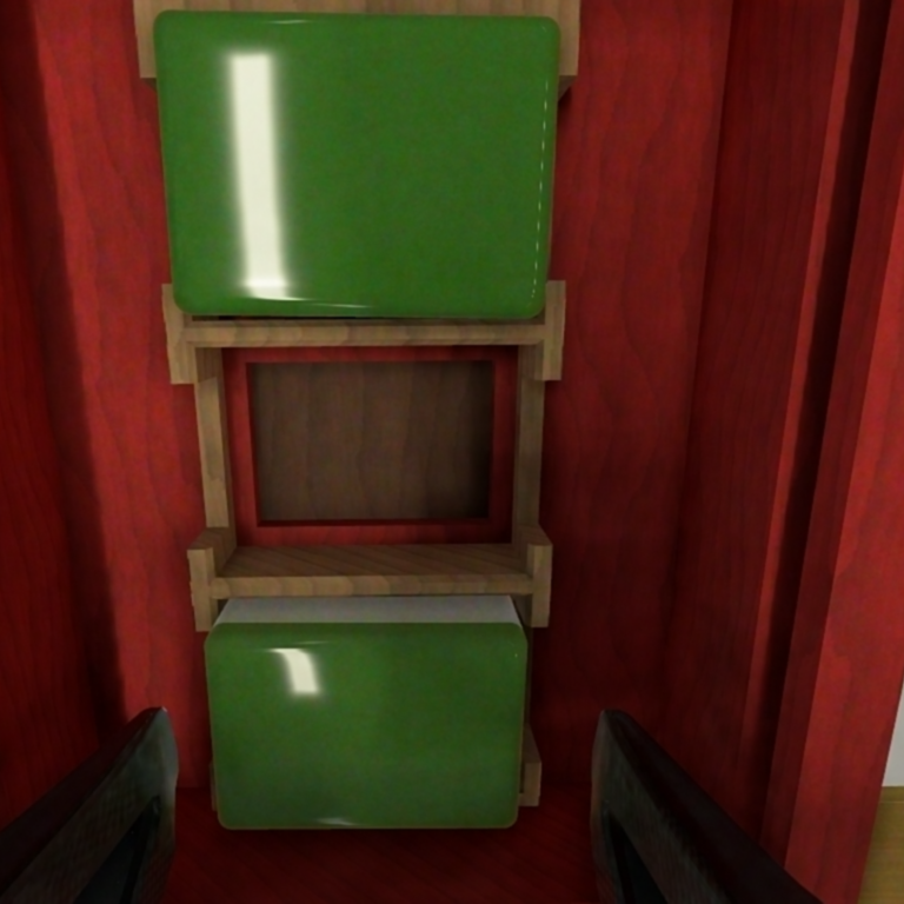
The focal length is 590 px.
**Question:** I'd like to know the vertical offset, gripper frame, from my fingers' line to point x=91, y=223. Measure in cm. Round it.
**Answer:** Up 7 centimeters

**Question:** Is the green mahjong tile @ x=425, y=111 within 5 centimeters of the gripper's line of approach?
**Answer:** Nope

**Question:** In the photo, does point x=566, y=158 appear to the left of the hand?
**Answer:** Nope

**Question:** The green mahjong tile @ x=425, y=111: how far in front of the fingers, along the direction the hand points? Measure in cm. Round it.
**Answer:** 2 centimeters

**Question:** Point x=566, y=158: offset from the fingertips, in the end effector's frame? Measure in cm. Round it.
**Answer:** Right 3 centimeters, up 8 centimeters, forward 5 centimeters

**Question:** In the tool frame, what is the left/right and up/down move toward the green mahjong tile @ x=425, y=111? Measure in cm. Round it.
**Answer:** Right 1 centimeter; up 9 centimeters

